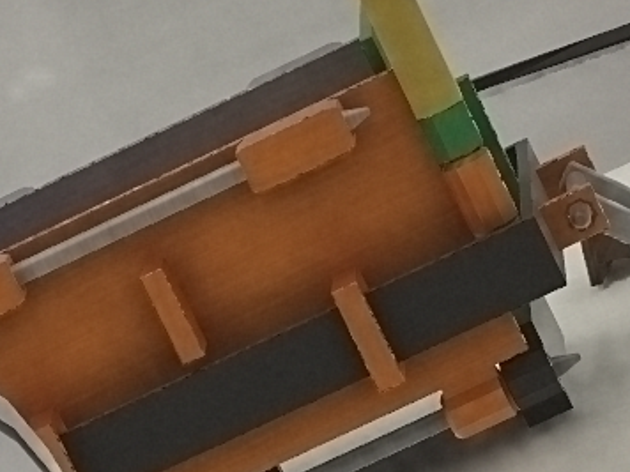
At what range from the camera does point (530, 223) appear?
1476mm

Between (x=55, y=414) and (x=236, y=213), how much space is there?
78 mm

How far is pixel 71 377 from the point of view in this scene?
150.5 cm

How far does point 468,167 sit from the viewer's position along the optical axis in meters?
1.481

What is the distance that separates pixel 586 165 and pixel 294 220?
113 mm

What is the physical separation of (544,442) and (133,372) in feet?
0.391

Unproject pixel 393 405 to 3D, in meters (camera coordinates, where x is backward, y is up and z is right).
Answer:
(-1.505, -0.049, 0.023)

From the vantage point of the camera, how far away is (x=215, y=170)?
4.898 ft

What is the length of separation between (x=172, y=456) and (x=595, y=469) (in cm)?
13.0

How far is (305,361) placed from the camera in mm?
1486

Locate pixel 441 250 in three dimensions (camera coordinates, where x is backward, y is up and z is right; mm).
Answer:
(-1496, -4, 36)

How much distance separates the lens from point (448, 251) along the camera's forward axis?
1496 mm

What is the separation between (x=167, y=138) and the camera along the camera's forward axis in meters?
1.581

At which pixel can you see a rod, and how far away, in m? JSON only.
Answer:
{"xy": [27, 269], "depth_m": 1.490}

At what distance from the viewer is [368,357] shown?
1480 mm
